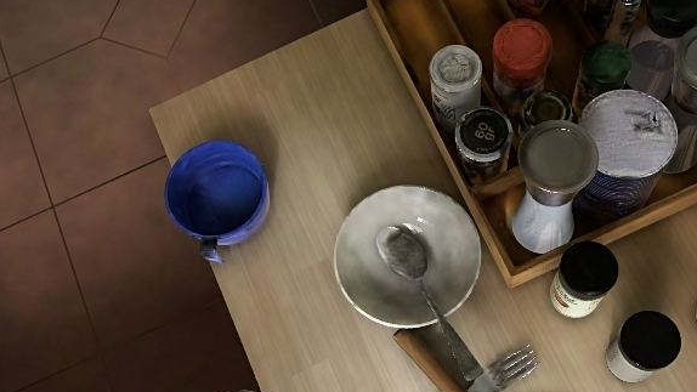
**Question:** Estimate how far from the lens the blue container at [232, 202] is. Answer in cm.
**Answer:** 96.7 cm

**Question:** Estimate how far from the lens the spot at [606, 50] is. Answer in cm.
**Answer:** 85.2 cm

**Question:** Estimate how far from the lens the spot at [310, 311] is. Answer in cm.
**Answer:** 92.1 cm

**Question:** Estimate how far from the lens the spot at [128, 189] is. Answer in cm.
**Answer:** 201.6 cm

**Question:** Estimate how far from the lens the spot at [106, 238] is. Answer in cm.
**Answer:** 198.5 cm

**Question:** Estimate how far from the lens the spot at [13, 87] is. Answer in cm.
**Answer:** 214.2 cm

